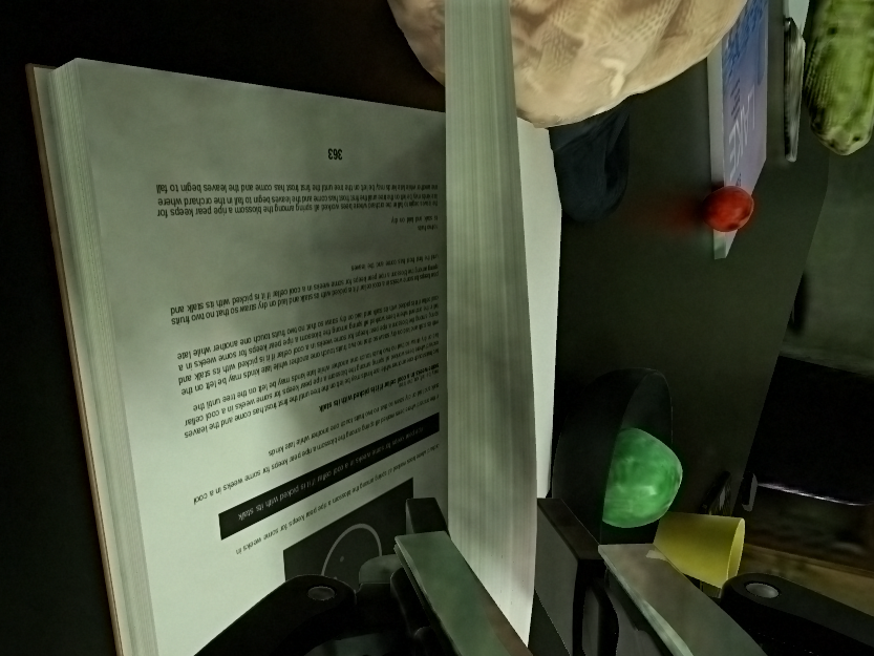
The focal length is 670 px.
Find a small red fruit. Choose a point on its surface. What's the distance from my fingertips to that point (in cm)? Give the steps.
Where the fingertips would meet: at (481, 533), depth ≈ 16.6 cm
Small red fruit: at (727, 213), depth ≈ 69.7 cm
Forward = object depth − fingertip depth = 69.7 − 16.6 = 53.1 cm
Right of the fingertips ≈ 36.6 cm
Down from the fingertips ≈ -22.8 cm
Distance = √(forward² + right² + down²) = √(53.1² + 36.6² + (-22.8)²) = 68.4 cm
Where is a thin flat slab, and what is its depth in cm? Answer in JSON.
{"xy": [795, 41], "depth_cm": 94.1}
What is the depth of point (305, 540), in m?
0.250
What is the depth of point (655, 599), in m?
0.096
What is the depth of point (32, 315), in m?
0.186
